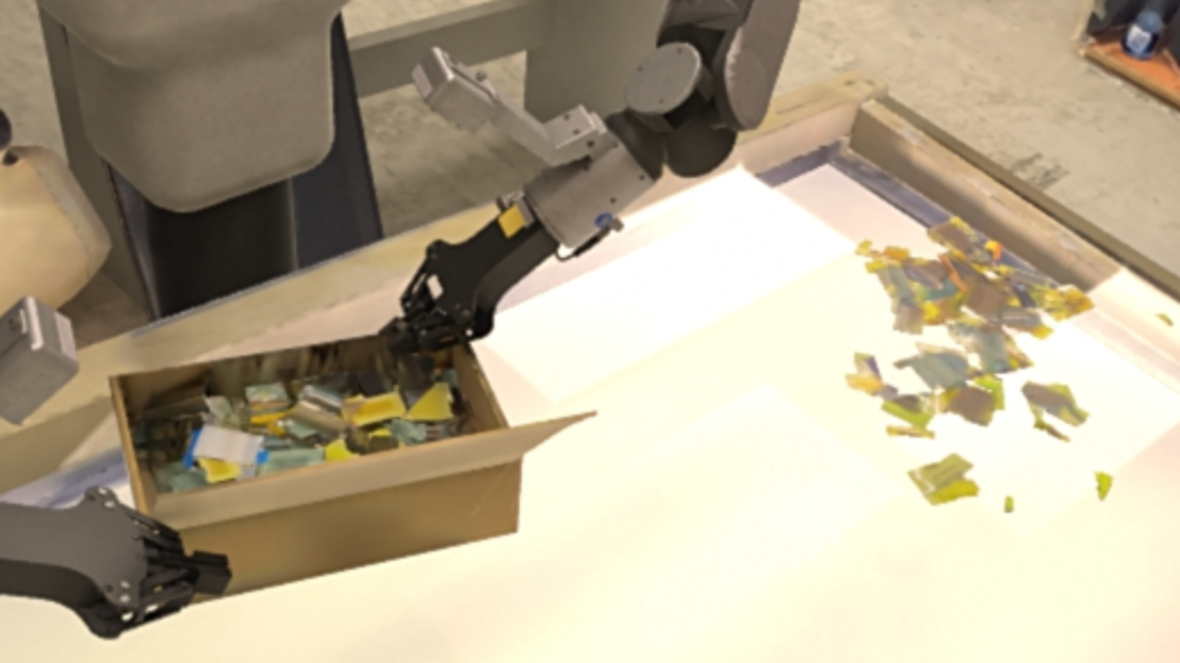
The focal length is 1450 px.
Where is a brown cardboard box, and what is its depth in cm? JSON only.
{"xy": [354, 513], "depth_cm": 94.0}
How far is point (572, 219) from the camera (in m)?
1.000
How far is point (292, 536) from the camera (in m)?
0.931
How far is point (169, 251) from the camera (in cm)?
128.7
